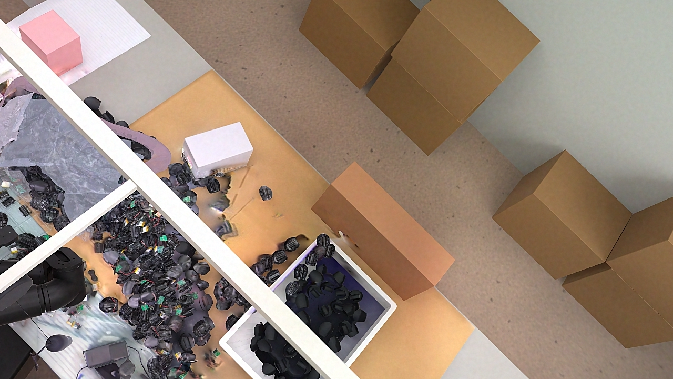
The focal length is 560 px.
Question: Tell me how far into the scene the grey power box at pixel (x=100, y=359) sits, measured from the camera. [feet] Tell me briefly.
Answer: The grey power box at pixel (x=100, y=359) sits about 5.9 feet away.

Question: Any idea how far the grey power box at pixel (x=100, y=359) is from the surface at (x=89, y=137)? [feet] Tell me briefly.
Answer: Around 3.4 feet.

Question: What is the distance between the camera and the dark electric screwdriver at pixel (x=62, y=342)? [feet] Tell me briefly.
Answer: Somewhere near 5.2 feet.

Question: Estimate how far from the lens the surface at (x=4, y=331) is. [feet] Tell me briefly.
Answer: 7.0 feet, roughly.

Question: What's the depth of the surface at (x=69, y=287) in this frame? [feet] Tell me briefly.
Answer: Roughly 4.9 feet.

